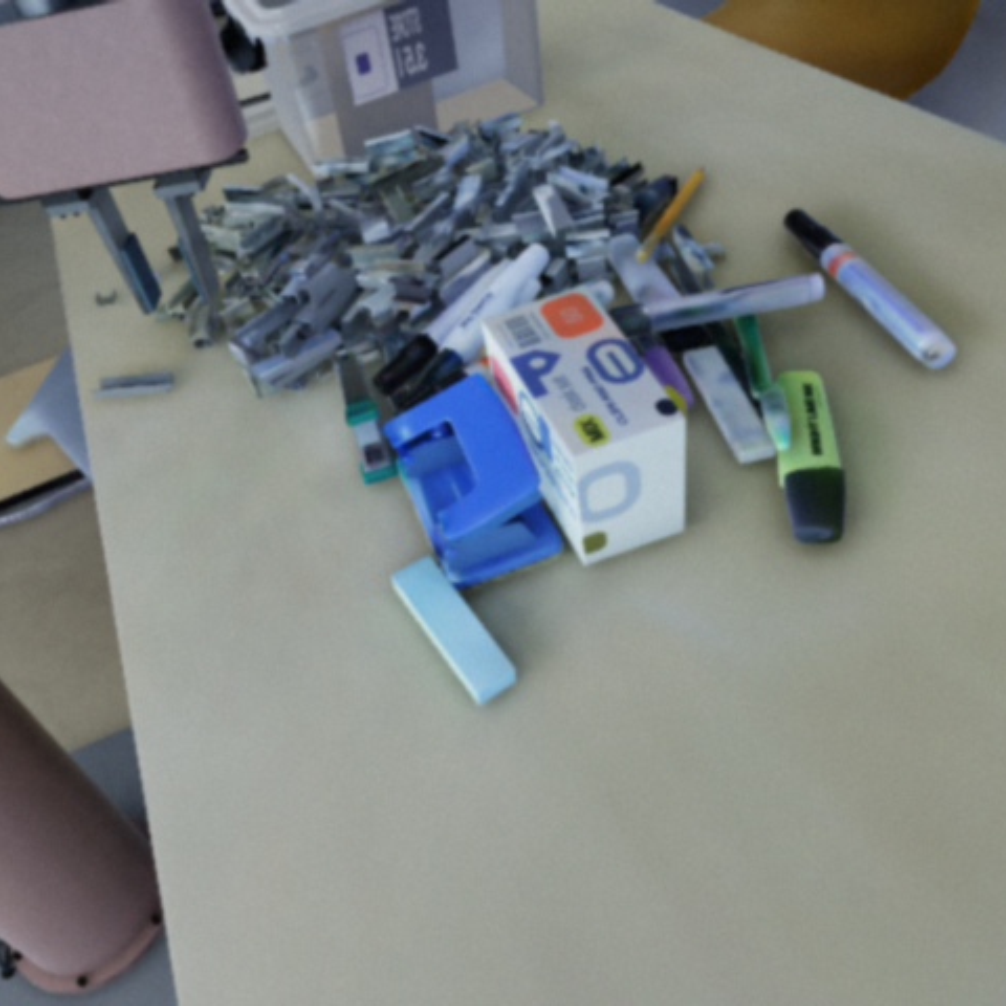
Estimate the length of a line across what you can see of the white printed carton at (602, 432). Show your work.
True size ≈ 12.1 cm
Endpoints: (543, 300), (651, 542)
Apparent size = √((651 − 543)² + (542 − 300)²) = 265 px
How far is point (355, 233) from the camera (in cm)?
62.1
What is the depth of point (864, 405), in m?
0.435
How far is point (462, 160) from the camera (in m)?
0.655
